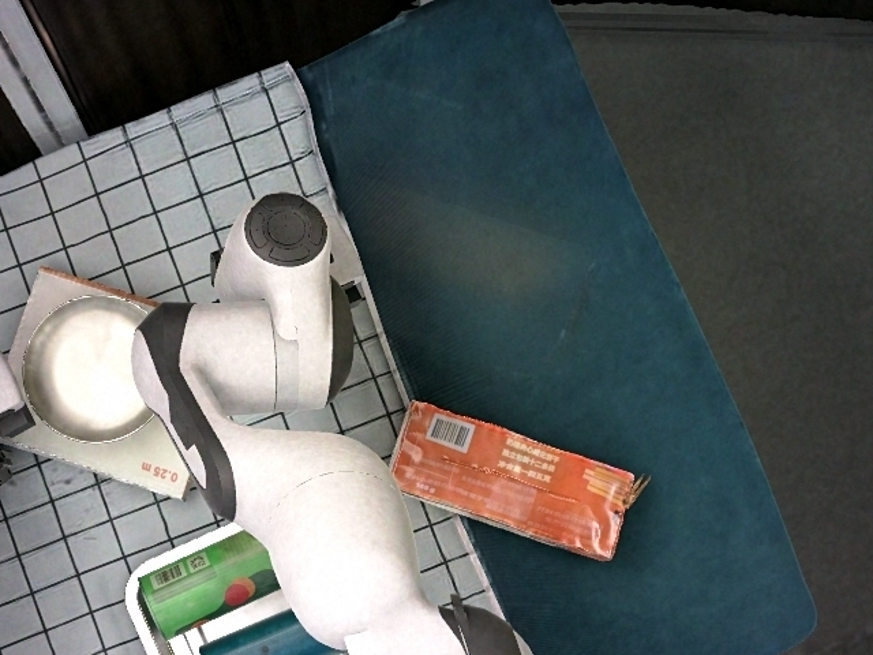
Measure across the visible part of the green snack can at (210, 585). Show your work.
True span ≈ 6.5 cm
Edges: (195, 551), (224, 615)
Span in pixels = sqrt((224 - 195)^2 + (615 - 551)^2) = 70 px
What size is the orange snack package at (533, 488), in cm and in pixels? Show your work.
True span ≈ 22.3 cm
Edges: (395, 444), (623, 517)
Span in pixels = sqrt((623 - 395)^2 + (517 - 444)^2) = 239 px
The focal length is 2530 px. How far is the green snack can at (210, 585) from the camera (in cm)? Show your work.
Depth = focal length * true span / span in pixels = 2530 * 6.5 / 70 = 234.9 cm
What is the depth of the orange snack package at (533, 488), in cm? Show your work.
Depth = focal length * true span / span in pixels = 2530 * 22.3 / 239 = 236.1 cm
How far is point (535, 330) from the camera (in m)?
2.440
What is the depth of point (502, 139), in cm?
247.4
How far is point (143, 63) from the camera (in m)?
2.598
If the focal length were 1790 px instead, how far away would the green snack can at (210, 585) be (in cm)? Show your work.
Depth = focal length * true span / span in pixels = 1790 * 6.5 / 70 = 166.2 cm
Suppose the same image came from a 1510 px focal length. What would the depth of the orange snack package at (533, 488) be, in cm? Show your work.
Depth = focal length * true span / span in pixels = 1510 * 22.3 / 239 = 140.9 cm
